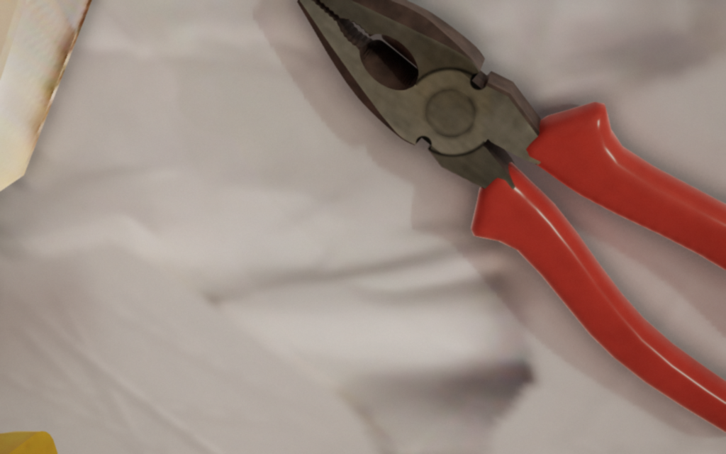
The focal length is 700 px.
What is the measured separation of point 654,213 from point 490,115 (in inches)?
2.05

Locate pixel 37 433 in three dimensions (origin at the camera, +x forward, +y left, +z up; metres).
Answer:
(0.090, 0.042, -0.027)

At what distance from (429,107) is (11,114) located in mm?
133

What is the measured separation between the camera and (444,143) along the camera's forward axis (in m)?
0.198

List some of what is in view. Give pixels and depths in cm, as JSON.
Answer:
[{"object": "red handled pliers", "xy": [492, 110], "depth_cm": 18.9}]

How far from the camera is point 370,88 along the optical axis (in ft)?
0.641

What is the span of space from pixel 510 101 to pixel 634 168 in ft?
0.125

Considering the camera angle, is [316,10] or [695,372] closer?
[316,10]

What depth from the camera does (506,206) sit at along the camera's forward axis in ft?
0.658

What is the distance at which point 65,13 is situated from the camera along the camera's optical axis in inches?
8.25

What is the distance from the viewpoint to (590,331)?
0.215 meters

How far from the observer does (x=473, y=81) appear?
18.7 cm

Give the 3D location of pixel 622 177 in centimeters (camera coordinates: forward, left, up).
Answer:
(18.8, -7.0, 1.3)

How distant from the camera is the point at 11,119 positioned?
22.3cm

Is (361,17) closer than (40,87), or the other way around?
(361,17)

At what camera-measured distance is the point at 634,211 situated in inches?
7.53

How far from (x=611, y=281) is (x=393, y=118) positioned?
0.275ft

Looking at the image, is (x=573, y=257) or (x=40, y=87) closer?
(x=573, y=257)
